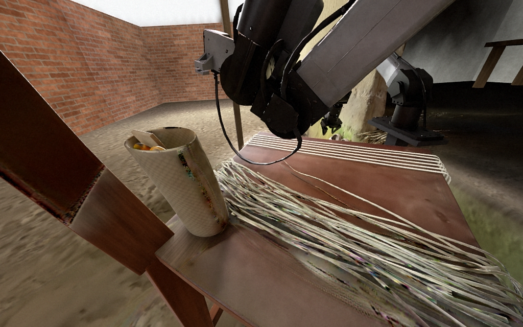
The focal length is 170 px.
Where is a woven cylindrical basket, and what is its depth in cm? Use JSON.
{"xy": [185, 175], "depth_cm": 15.8}
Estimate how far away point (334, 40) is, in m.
0.145
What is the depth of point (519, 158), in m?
0.569
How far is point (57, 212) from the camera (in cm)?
14.0
